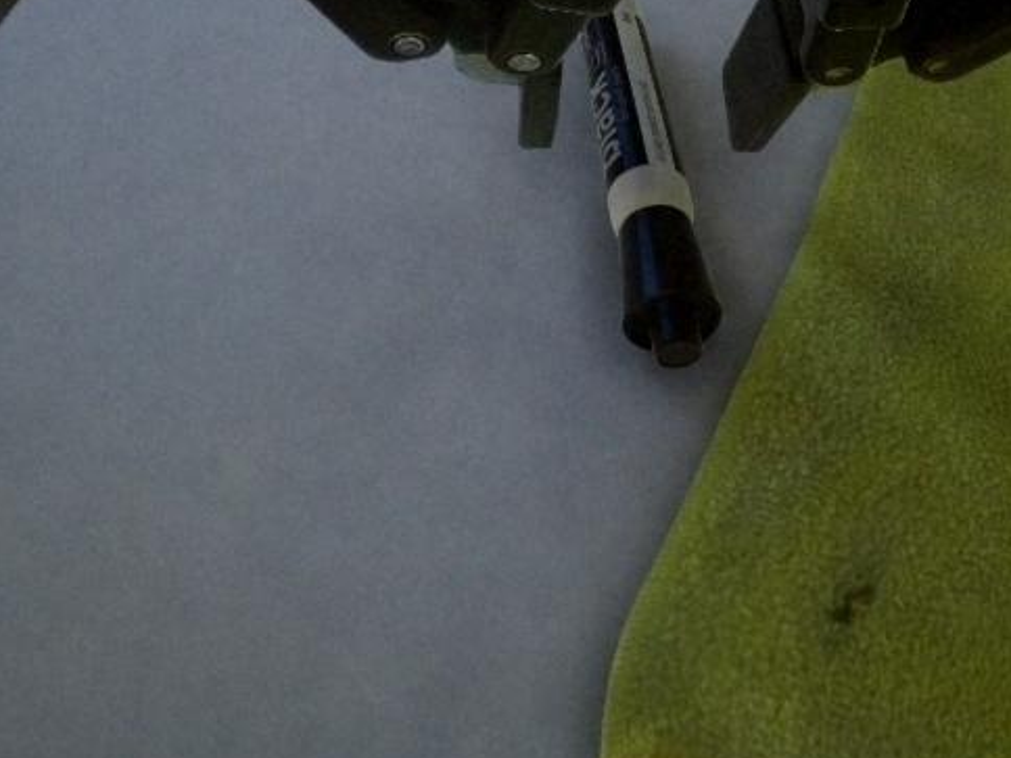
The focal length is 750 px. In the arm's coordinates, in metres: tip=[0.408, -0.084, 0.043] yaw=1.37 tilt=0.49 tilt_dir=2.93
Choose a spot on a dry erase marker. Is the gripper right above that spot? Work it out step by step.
Dry erase marker: pixel (610, 63)
Going straight down, the gripper lands at: (631, 164)
Error right in the image ≈ -0.004 m
Error up in the image ≈ 0.019 m
Image right, in the arm's axes = (cos(yaw), sin(yaw)) = (cos(1.37), sin(1.37)) = (0.199, 0.980)
Image up, in the arm's axes = (-sin(yaw), cos(yaw)) = (-0.980, 0.199)
Move = error right × image right + error up × image up = -0.004 × (0.199, 0.980) + 0.019 × (-0.980, 0.199) = (-0.019, 0.000) m
Goal = tip + move = (0.408, -0.084) + (-0.019, 0.000) = (0.389, -0.084) m
Length of the move = √((-0.019)² + 0.000²) = 0.019 m
Lined up (within 0.02 m)? 0.019 < 0.02, so yes
